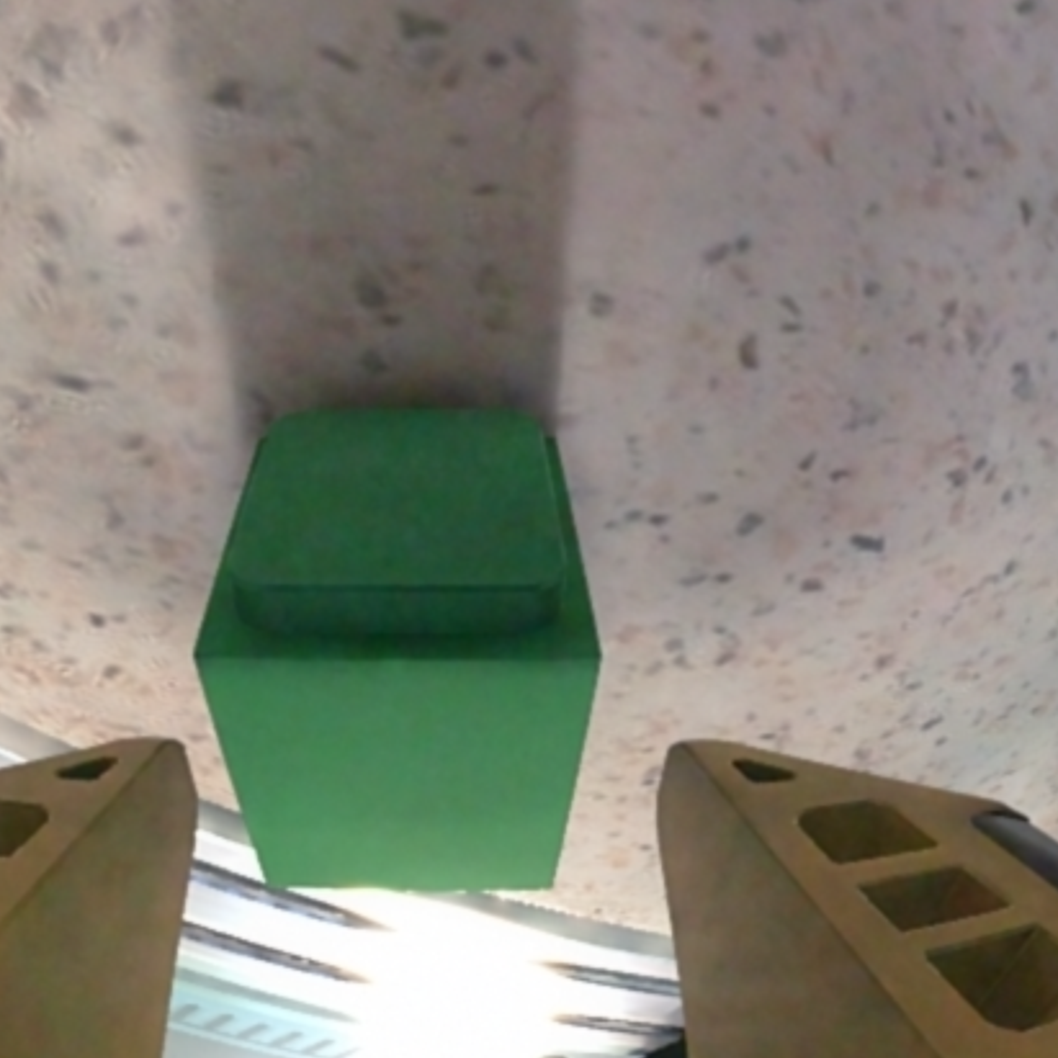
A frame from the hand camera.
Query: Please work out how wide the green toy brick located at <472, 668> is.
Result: About 0.03 m
